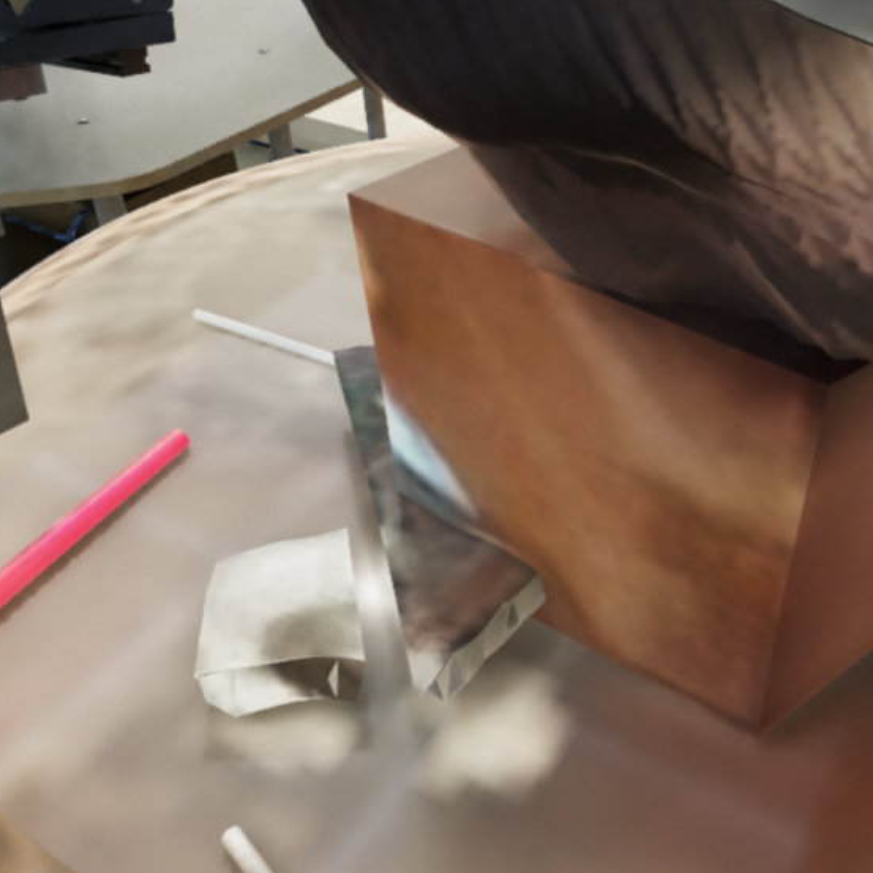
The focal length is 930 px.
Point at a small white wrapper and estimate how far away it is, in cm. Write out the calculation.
Location: (295, 640)
Edge pixels: (200, 633), (358, 614)
Apparent span = sqrt((358 - 200)**2 + (633 - 614)**2) = 159 px
Real span ~ 4.2 cm
Depth = focal length * real span / apparent span = 930 * 4.2 / 159 = 24.6 cm
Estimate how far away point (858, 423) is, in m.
0.186
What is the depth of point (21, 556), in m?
0.285
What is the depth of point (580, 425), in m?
0.217
